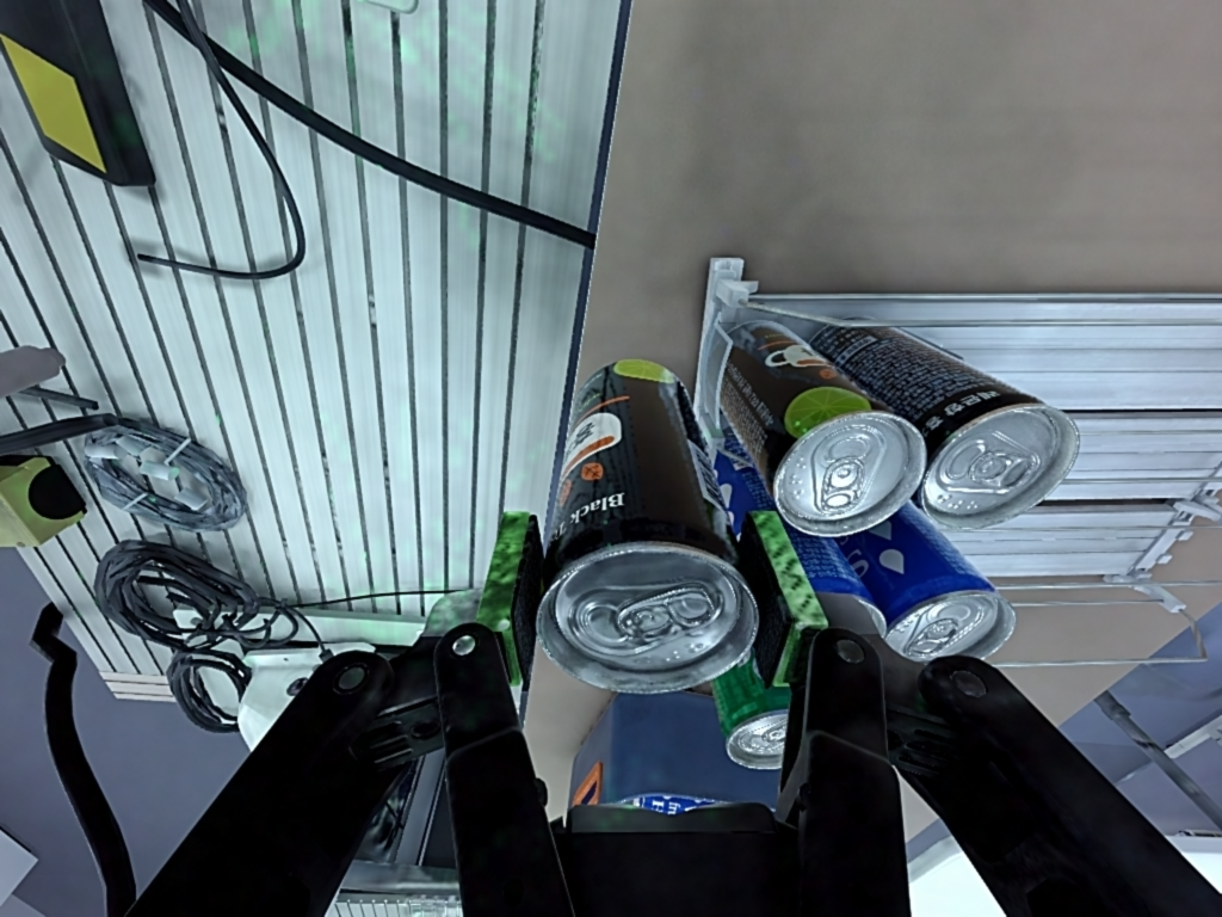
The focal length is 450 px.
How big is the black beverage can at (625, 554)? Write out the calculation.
Actual span ≈ 10.3 cm
Edge pixels: (575, 401), (671, 691)
Span in the image = √((671 − 575)² + (691 − 401)²) = 305 px
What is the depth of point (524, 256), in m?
0.36
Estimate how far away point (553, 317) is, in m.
0.39
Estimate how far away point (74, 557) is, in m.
0.51
